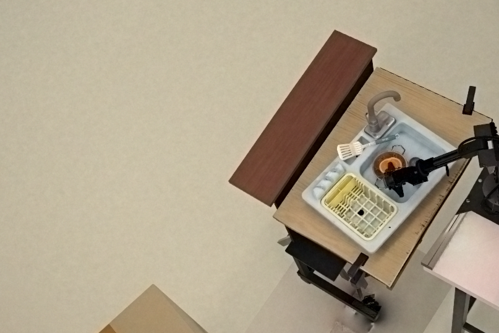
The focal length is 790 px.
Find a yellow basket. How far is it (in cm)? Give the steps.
Position in the image: (333, 202)
Edges: (334, 186), (384, 226)
Span in the image = sqrt((384 - 334)^2 + (226 - 186)^2) = 64 px
Physical span ≈ 18.5 cm
Depth = focal length * physical span / span in the image = 790 * 18.5 / 64 = 228.4 cm
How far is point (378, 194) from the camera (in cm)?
220.3
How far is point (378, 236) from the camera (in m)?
2.158
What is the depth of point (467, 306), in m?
2.440
